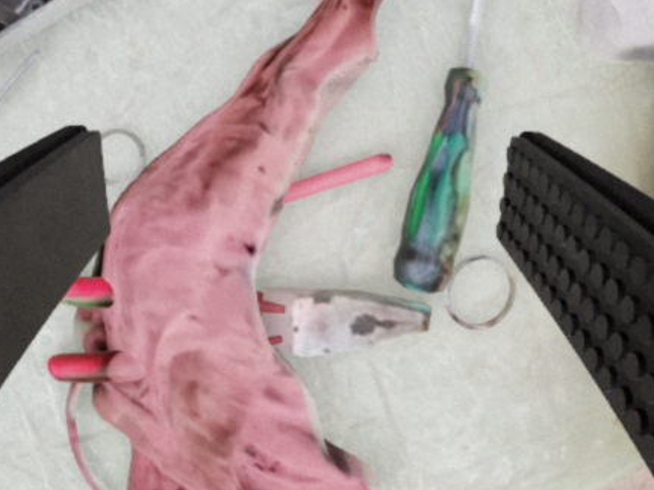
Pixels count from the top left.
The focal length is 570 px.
### Need depth of the red handled pliers seen at (285, 325) from the camera.
The z-distance from the camera to the red handled pliers seen at (285, 325) is 290mm.

### In terms of distance from the camera, does the point at (415, 245) exceed the point at (562, 151)? True or false?
true

### What's the depth to the pinkish red cloth seen at (267, 452)?
In this image, the depth of the pinkish red cloth seen at (267, 452) is roughly 287mm.

### Depth check: is the point at (31, 153) in front of the green handled screwdriver seen at (441, 232) from the camera's point of view? True or false?
true

### Please give distance of the red handled pliers seen at (285, 325) from the pinkish red cloth seen at (267, 452).
The direct distance between the red handled pliers seen at (285, 325) and the pinkish red cloth seen at (267, 452) works out to 69mm.

